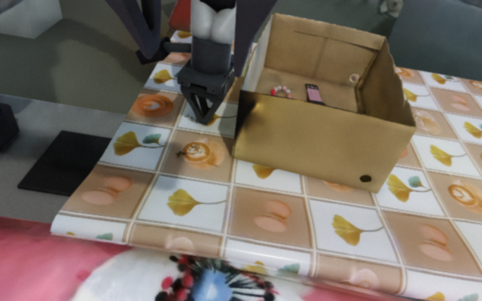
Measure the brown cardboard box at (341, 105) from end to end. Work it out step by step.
True size ~ 24.7 cm
Endpoints: (243, 81), (415, 123)
Apparent size = sqrt((415 - 243)**2 + (123 - 81)**2) = 177 px
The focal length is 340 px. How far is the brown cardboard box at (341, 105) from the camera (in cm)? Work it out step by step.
Depth = focal length * true size / apparent size = 340 * 24.7 / 177 = 47.4 cm
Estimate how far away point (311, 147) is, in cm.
46.8
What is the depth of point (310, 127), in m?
0.45
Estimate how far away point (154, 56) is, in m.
0.49
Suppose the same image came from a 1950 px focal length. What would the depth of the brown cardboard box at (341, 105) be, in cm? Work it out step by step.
Depth = focal length * true size / apparent size = 1950 * 24.7 / 177 = 272.1 cm
